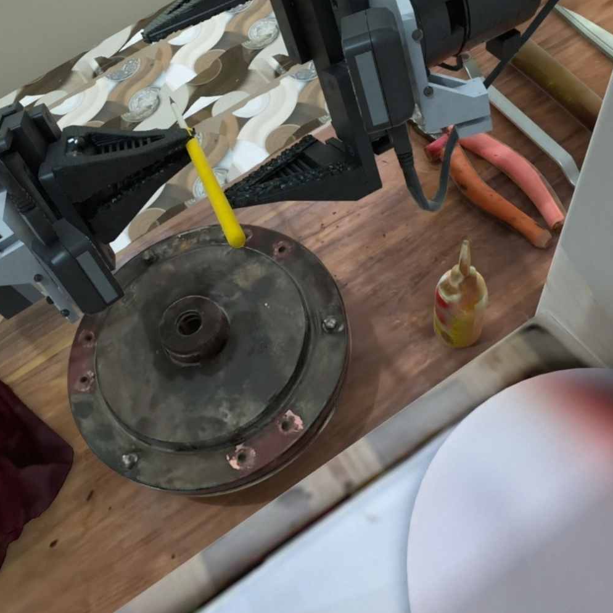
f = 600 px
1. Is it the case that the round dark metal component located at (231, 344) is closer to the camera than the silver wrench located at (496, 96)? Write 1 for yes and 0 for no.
1
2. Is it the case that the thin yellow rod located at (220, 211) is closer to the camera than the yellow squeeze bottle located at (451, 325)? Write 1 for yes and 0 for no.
1
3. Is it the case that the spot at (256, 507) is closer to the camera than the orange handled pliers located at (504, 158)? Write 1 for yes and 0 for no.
1
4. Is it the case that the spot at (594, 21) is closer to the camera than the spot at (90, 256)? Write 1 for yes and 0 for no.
0
